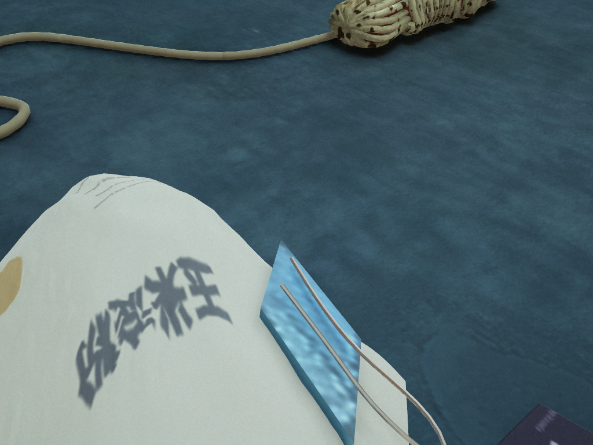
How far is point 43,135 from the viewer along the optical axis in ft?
1.869

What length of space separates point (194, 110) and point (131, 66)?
0.074 meters

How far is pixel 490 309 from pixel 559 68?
297 millimetres

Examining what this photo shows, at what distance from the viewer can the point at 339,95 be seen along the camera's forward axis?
639 millimetres

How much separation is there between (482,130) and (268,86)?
0.139 meters

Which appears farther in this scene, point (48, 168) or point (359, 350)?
point (48, 168)

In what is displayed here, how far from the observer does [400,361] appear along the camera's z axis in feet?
1.393

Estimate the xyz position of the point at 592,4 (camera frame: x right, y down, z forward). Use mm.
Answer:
(241, -177, 814)

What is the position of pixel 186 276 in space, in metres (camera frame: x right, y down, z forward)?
(-0.034, 0.016, 0.305)

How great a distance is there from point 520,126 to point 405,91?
7.9 cm

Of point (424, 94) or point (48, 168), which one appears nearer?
point (48, 168)

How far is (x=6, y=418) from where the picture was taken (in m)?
0.278

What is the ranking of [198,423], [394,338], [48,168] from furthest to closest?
[48,168] > [394,338] > [198,423]

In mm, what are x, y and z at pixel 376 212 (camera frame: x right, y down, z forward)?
(42, -5, 523)

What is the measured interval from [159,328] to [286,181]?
266 millimetres

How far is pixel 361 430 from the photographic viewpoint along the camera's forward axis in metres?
0.280

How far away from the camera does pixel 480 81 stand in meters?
0.672

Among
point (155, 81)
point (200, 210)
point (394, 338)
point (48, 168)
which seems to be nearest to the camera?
point (200, 210)

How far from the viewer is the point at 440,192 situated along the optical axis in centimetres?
54.5

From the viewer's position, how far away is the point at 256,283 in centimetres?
31.3

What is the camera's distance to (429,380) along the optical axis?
41.6 cm

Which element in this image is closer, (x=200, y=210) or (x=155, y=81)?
(x=200, y=210)

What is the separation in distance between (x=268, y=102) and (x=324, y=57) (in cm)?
8.4
